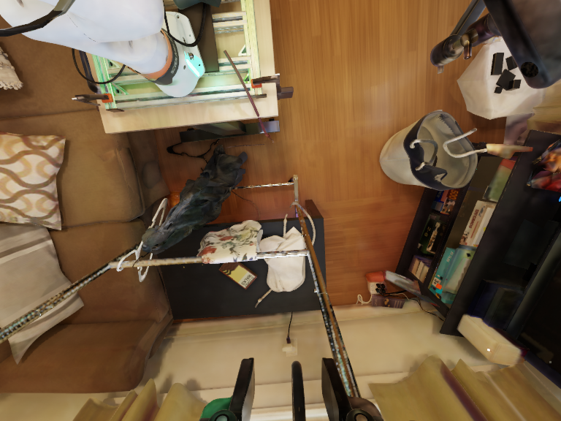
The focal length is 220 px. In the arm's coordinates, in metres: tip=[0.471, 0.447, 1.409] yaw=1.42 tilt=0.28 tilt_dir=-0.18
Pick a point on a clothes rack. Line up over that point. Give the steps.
Clothes rack: at (340, 349)
Spot straight below the gripper: (282, 171)
Gap right in the picture ≈ 0.093 m
Gap up in the picture ≈ -0.187 m
Picture right, in the arm's axes = (cos(yaw), sin(yaw)) = (cos(1.42), sin(1.42)) = (0.150, 0.989)
Picture up, in the arm's axes = (-sin(yaw), cos(yaw)) = (-0.989, 0.150)
Move = gap right × picture right + gap up × picture up = 0.093 × (0.150, 0.989) + (-0.187) × (-0.989, 0.150) = (0.199, 0.064) m
Goal = tip + move = (0.471, 0.447) + (0.199, 0.064) = (0.670, 0.511) m
Distance to move = √(0.199² + 0.064²) = 0.209 m
Lined up already (within 0.02 m)? 0.209 ≥ 0.02, so no
